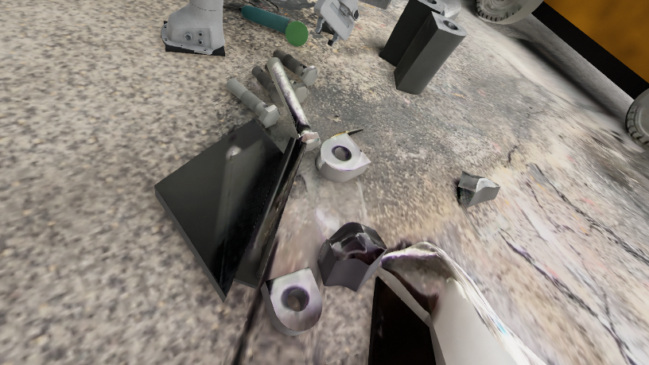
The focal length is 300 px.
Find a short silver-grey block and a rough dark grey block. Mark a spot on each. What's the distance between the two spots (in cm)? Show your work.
Short silver-grey block: at (305, 280), depth: about 69.9 cm
Rough dark grey block: at (349, 254), depth: about 73.4 cm
Gap in the image plane: about 11.8 cm
Depth gap = 73.4 - 69.9 = 3.5 cm
Straight-line distance = sqrt(gap in the image plane^2 + depth gap^2) = sqrt(11.8^2 + 3.5^2) = 12.3 cm
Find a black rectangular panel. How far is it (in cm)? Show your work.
Location: (218, 217)
Edge pixels: (187, 246), (295, 177)
Size in pixels = sqrt((295 - 187)^2 + (246 - 177)^2) = 128 px
Real size: about 29.1 cm
Depth = focal length * real size / size in pixels = 300 * 29.1 / 128 = 68.2 cm
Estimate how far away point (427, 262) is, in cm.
83.8
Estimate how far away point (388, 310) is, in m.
0.750
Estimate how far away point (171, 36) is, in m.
1.053
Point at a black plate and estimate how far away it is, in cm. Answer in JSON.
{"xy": [405, 340], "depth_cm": 71.9}
